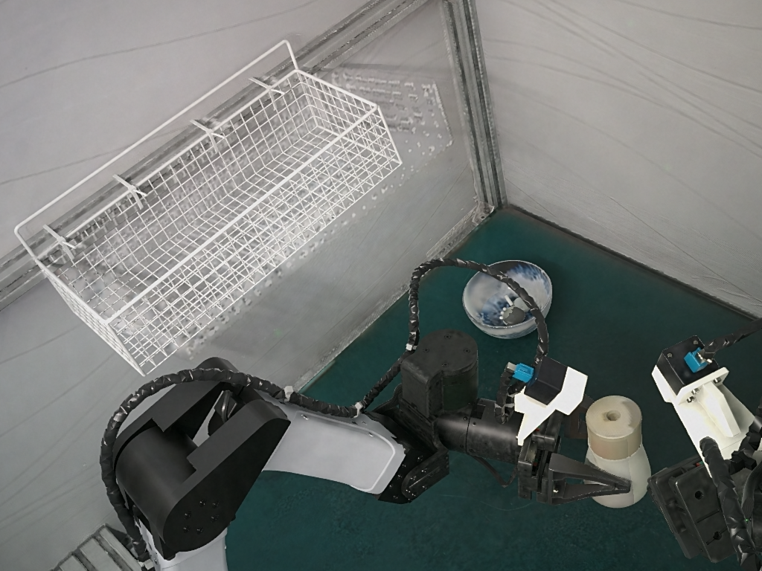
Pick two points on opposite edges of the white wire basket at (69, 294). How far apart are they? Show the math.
Actual size: about 36.2 cm
Opposite edges: (71, 309), (339, 87)
Size in the image = sqrt((339 - 71)^2 + (309 - 87)^2) = 348 px
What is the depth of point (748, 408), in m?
1.075
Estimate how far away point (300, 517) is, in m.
1.103
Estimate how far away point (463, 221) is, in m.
1.434
